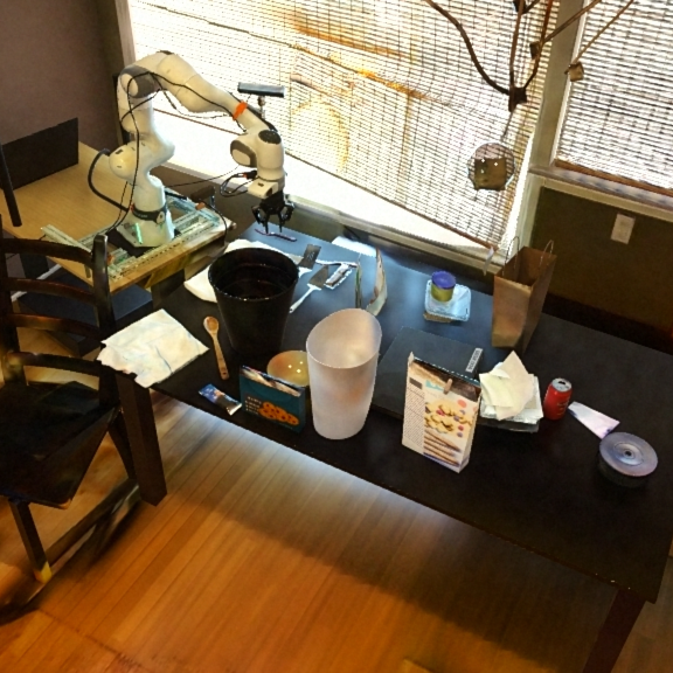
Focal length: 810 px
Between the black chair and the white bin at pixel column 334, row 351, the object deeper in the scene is the black chair.
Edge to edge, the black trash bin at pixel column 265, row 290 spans 0.7 ft.
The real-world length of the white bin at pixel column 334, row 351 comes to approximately 1.2 ft.
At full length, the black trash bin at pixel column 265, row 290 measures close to 1.1 ft.
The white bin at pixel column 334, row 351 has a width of 0.6 ft.
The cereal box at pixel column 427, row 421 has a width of 0.6 ft.
